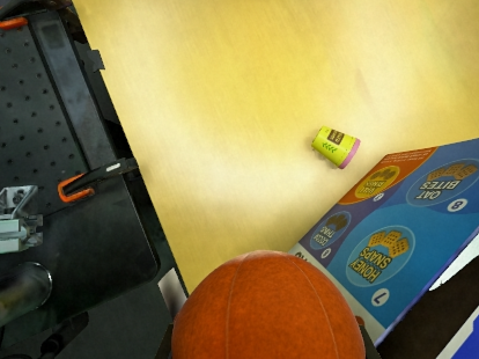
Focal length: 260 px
> Is the yellow play dough tub near (337, 149) positioned to the left or right of the gripper in this frame?
Right.
> Find how much the yellow play dough tub near (337, 149) is above or below the end effector axis, per the wrist camera. [cm]
Up: 6.0 cm.
> Teleop check — nudging the hand 10 cm forward, would it still be short of the yellow play dough tub near (337, 149)? Return a boolean.
True
